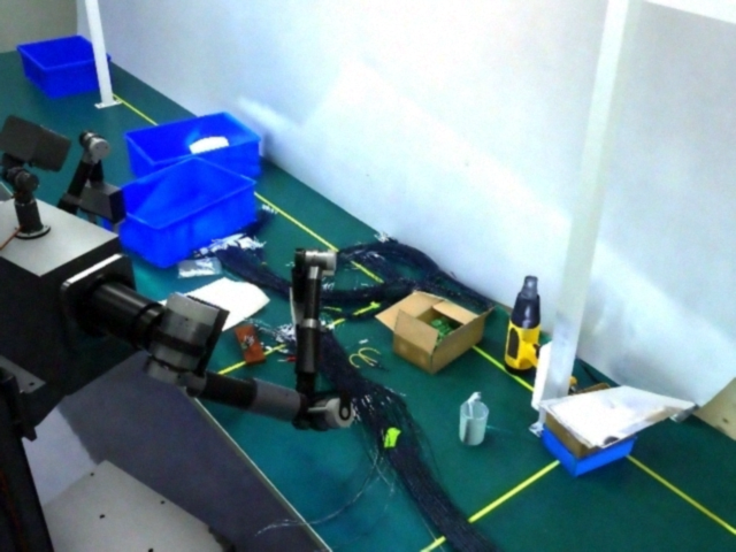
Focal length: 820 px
Question: Checking: how far is the open cardboard box at <420, 336> from point <358, 294> in metres? Leave out the unit.
Answer: 0.33

Question: Can you measure point <299, 476> to the translucent container at <476, 431> in metres? Leave out the unit.
Answer: 0.41

Question: Depth-wise, which is further back, the translucent container at <476, 431> or point <179, 113>?
Answer: point <179, 113>

Question: For this image, determine the depth of the open cardboard box at <420, 336>. Give it in metres. Leave out the unit.
Answer: 2.09

Question: hey which is further back, point <281, 196> or point <358, 294>
Answer: point <281, 196>

Question: Work out how far point <239, 533> is from the camera's viewpoint. Give it in metres. Leave out the unit.
Answer: 2.61

Question: Camera distance of point <114, 160> in metres? Leave out the unit.
Answer: 3.17

